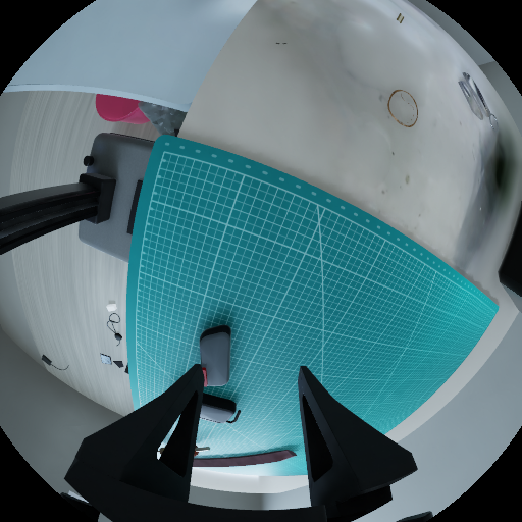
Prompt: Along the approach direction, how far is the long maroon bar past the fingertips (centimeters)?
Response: 3.7 cm.

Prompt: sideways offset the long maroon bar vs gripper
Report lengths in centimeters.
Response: 3.0 cm to the right.

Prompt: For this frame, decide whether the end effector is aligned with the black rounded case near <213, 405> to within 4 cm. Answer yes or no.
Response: No.

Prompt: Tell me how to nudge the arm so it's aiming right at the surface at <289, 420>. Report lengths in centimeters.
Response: 4.0 cm to the right / 16.0 cm down.

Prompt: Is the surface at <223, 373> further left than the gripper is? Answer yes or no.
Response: Yes.

